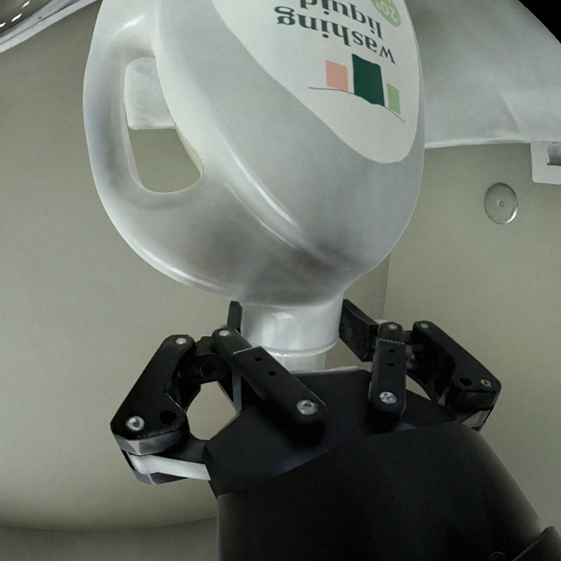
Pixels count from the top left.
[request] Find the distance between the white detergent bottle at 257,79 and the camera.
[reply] 3.2 inches
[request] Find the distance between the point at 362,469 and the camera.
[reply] 1.4 inches
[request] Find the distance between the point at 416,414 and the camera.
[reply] 2.9 inches
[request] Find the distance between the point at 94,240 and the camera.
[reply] 22.0 inches
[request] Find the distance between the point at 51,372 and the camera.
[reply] 21.7 inches
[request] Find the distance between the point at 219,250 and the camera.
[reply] 4.2 inches
